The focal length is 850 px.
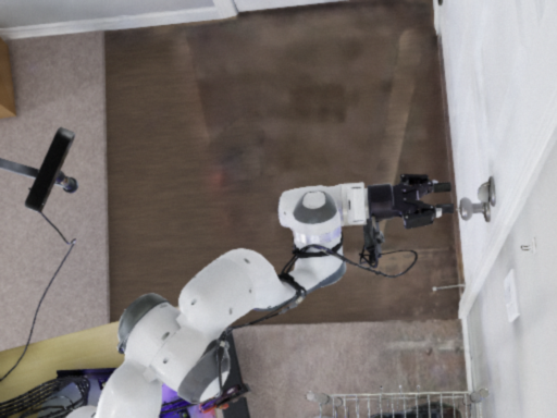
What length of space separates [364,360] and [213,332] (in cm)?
138.1

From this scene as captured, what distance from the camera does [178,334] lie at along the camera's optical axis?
57.00 inches

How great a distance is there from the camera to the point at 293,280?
1.644 m

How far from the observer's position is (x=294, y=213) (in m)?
1.676

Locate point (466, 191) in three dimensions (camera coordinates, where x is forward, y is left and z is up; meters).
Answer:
(2.409, -0.532, 0.051)

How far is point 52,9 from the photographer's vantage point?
304.5 cm

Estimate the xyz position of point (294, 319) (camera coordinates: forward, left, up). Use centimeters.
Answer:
(282.5, -5.2, -36.7)

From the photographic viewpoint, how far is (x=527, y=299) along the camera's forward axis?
1352 millimetres

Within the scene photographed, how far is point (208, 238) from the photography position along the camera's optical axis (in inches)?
115.67

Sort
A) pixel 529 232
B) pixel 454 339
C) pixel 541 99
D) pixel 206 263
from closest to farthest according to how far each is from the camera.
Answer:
pixel 541 99 < pixel 529 232 < pixel 454 339 < pixel 206 263

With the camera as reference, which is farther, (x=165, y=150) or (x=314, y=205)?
(x=165, y=150)

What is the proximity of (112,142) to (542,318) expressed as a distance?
2.141 meters

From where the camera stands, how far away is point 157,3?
3.034 metres

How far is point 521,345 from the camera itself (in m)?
1.463

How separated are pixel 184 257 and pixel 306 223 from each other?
134.8 centimetres

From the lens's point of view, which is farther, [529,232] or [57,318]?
[57,318]

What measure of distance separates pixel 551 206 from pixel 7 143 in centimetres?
247.2
